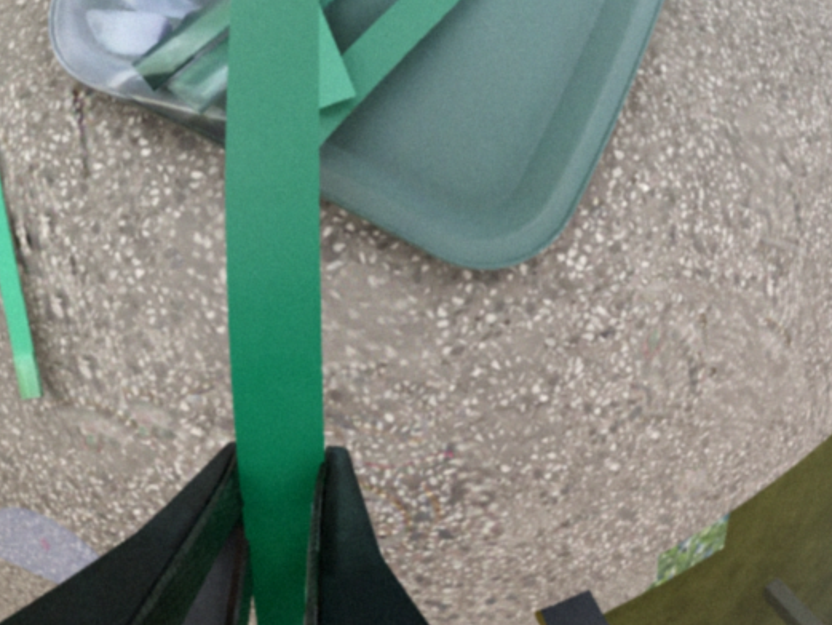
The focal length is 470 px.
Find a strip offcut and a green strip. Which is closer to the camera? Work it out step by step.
Strip offcut: pixel (178, 50), depth ≈ 13.9 cm
Green strip: pixel (265, 290), depth ≈ 7.8 cm
Comparison: 7.8 < 13.9
Answer: green strip
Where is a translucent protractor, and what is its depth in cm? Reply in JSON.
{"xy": [61, 555], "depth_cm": 19.2}
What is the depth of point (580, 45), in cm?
15.2
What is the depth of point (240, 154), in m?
0.075
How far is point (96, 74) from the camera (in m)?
0.139
